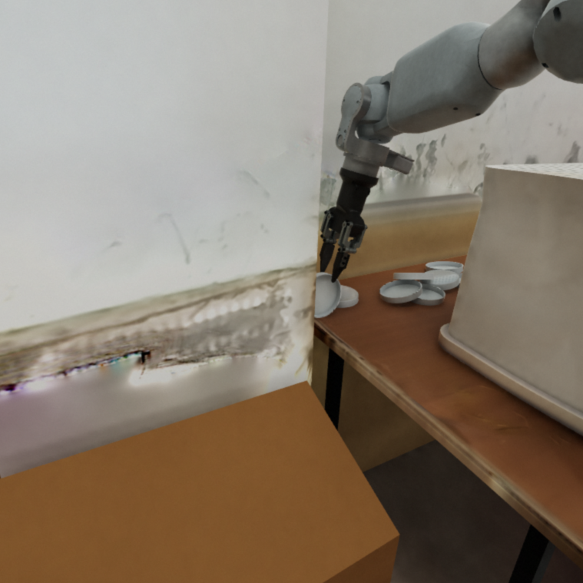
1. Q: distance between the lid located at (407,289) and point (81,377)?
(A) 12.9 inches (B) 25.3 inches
B
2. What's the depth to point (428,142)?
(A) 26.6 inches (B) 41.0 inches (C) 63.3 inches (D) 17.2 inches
B
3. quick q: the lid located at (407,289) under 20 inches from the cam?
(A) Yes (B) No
B
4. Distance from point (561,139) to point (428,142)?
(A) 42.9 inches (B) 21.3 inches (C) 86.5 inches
B
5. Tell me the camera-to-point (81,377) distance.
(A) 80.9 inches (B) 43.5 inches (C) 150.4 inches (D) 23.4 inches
D
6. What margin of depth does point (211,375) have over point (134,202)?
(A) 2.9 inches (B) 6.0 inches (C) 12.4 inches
B
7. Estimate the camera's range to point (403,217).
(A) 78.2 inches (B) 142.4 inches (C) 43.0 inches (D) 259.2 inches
C
